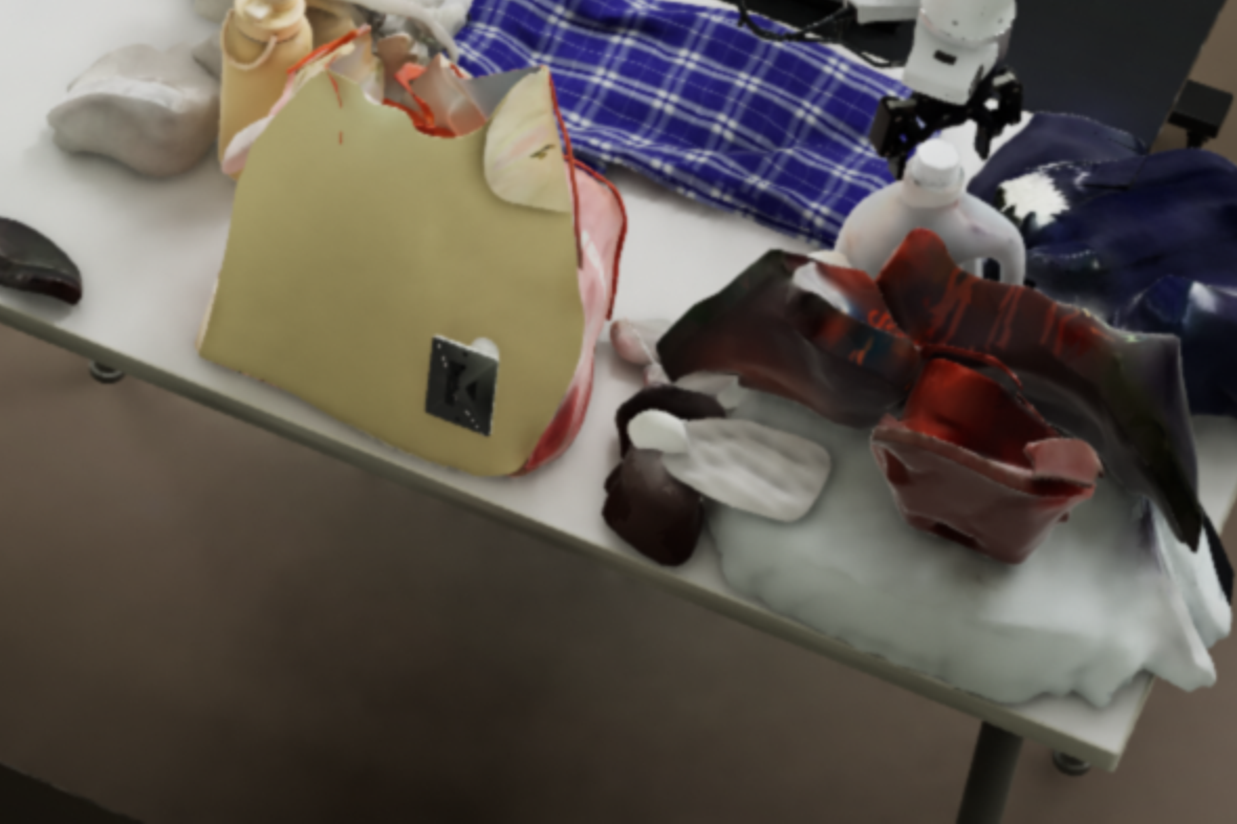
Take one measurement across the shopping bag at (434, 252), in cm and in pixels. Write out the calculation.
True size ≈ 38.8 cm
Edge pixels: (233, 206), (615, 295)
Size in pixels = √((615 - 233)² + (295 - 206)²) = 392 px
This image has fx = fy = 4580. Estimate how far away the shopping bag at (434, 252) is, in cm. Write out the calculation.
Distance = focal length × true size / size in pixels = 4580 × 38.8 / 392 = 453.3 cm
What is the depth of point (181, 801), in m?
5.365
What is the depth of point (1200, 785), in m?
5.444
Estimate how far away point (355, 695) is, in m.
5.483
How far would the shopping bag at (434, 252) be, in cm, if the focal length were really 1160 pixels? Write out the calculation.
Distance = focal length × true size / size in pixels = 1160 × 38.8 / 392 = 114.8 cm
